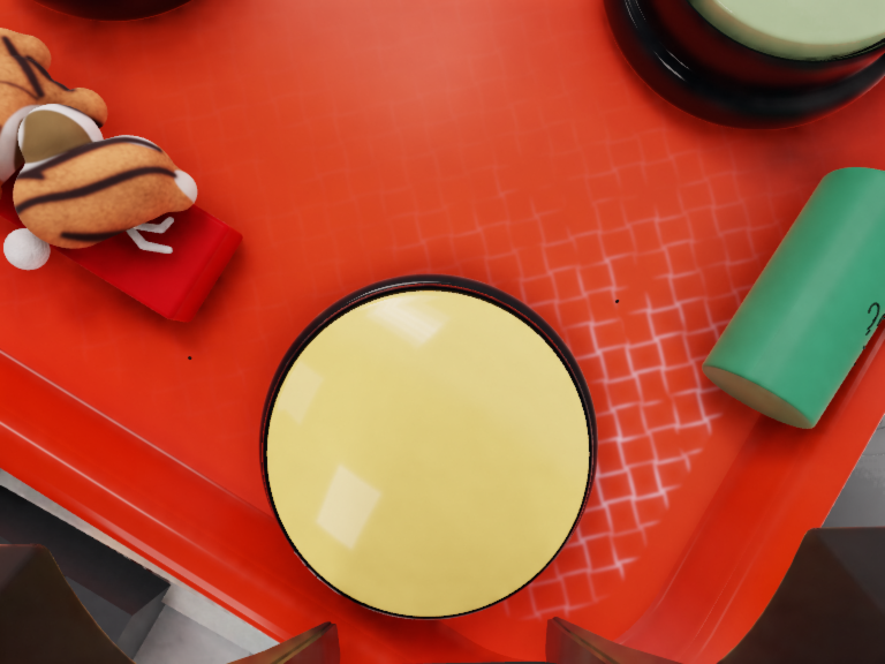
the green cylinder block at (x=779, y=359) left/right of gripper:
Right.
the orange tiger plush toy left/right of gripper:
Left.
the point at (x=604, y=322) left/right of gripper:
Right.
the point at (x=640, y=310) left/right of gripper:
Right.
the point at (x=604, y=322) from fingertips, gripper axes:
4.5 cm right, 5.6 cm up, 5.5 cm forward.
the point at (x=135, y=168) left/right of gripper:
Left.
